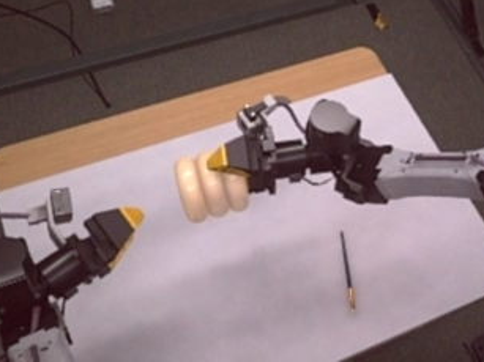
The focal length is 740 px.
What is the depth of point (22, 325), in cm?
93.1
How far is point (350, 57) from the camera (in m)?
1.610
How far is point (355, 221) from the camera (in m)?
1.362
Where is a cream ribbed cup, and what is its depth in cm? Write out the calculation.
Pixel: (215, 195)
Edge pixels: (203, 151), (219, 216)
Size in the image = sqrt((219 - 203)^2 + (216 - 151)^2) = 67 px
Physical size ≈ 10.1 cm
Distance = focal length * physical size / size in the image = 740 * 10.1 / 67 = 111.6 cm
